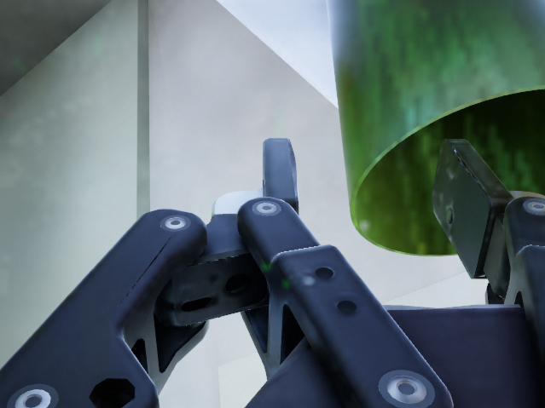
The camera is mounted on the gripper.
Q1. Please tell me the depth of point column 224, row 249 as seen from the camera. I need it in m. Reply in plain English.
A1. The range from the camera to point column 224, row 249 is 0.123 m.

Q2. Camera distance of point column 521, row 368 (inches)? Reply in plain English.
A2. Measured from the camera, point column 521, row 368 is 3.6 in away.

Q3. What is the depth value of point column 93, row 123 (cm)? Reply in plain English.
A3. The estimated depth of point column 93, row 123 from the camera is 115.4 cm.

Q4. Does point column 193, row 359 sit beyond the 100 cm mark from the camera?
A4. No.

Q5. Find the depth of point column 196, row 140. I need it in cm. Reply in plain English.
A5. Point column 196, row 140 has a depth from the camera of 97.8 cm.

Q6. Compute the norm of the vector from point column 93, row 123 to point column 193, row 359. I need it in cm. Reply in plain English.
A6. distance from point column 93, row 123 to point column 193, row 359 is roughly 54.9 cm

